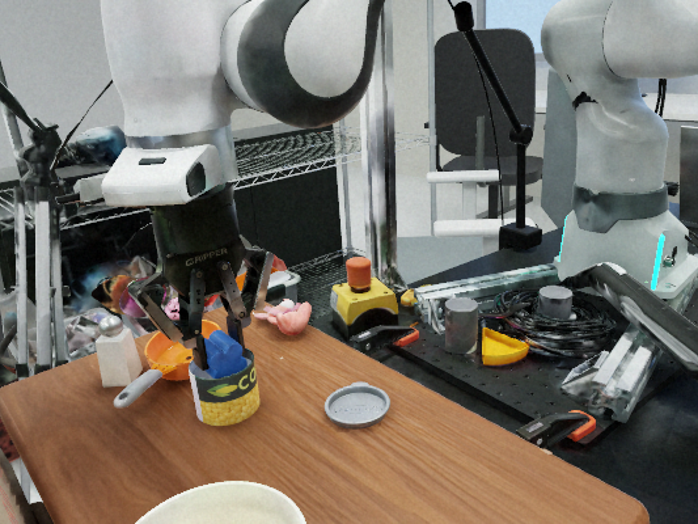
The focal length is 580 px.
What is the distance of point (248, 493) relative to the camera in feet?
1.370

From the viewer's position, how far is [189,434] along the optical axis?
0.573 m

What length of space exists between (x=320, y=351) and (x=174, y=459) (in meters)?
0.219

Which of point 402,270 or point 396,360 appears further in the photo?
point 402,270

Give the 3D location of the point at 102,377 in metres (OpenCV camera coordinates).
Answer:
(-0.276, 0.130, 0.660)

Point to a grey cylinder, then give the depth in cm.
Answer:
(455,328), 72.9 cm

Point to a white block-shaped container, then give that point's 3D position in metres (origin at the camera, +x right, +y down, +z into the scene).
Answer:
[113, 347], at (-0.260, 0.095, 0.648)

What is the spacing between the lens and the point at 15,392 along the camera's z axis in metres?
0.669

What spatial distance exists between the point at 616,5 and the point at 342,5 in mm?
412

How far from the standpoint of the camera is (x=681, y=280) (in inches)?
30.31

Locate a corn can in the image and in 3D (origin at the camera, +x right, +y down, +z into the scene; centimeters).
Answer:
(219,409), at (-12.7, 14.5, 57.2)

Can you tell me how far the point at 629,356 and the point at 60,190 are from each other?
0.623 metres

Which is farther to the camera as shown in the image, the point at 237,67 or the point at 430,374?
the point at 430,374

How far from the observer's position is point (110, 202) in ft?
1.453

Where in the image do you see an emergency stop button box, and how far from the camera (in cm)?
(363, 303), 81.1 cm

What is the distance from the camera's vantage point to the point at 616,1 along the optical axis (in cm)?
64.8

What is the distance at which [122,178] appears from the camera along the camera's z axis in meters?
0.439

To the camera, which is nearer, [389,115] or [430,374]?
[430,374]

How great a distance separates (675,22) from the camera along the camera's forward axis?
23.74 inches

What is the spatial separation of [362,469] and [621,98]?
0.566 meters

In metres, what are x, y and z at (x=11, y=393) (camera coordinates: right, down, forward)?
(-0.380, 0.148, 0.668)
